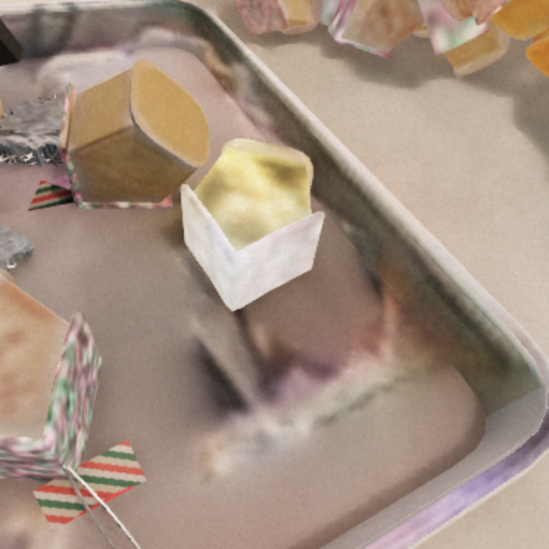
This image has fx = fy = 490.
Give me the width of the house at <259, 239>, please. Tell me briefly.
Probably around 0.073 m.
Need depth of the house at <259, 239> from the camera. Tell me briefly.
About 0.224 m.
